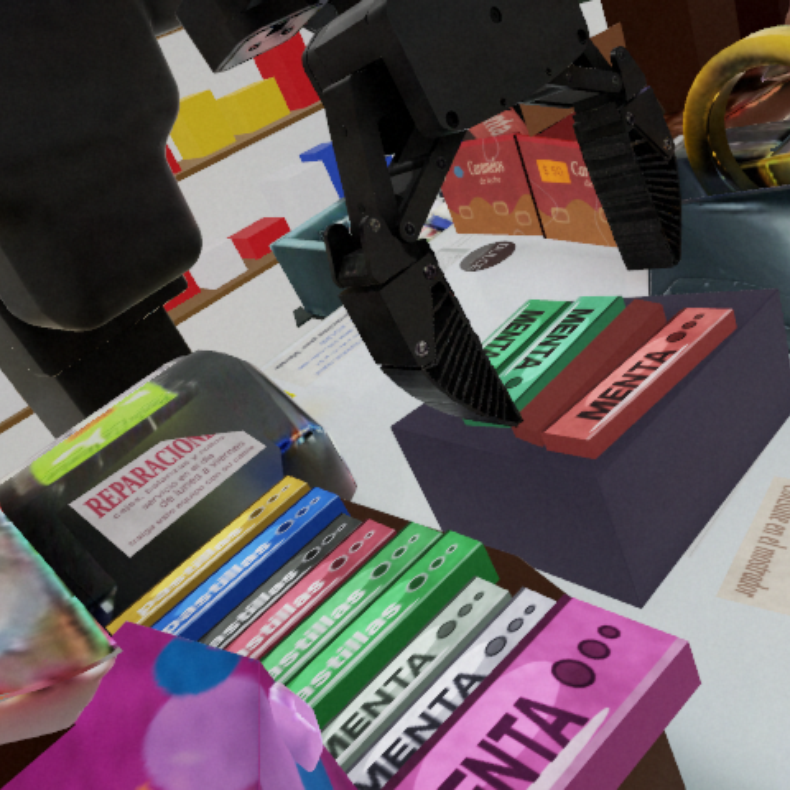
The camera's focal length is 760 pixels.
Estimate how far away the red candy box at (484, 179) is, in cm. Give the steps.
True size: about 7.9 cm
Edges: (475, 140), (497, 234)
Size in the image = sqrt((497 - 475)^2 + (234 - 140)^2) = 97 px
Depth = focal length * true size / size in the image = 760 * 7.9 / 97 = 61.9 cm
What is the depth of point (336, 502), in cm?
28.5
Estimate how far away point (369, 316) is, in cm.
24.9
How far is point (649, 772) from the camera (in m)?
0.223
